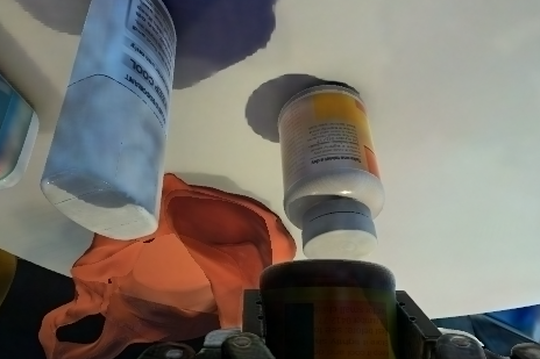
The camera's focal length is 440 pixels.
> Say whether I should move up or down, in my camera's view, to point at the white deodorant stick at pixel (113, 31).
Up
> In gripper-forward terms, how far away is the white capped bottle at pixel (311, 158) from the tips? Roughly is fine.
3 in
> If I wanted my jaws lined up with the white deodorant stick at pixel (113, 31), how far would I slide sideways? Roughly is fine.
Left: 3 in
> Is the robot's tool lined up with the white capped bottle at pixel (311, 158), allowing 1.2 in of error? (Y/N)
N
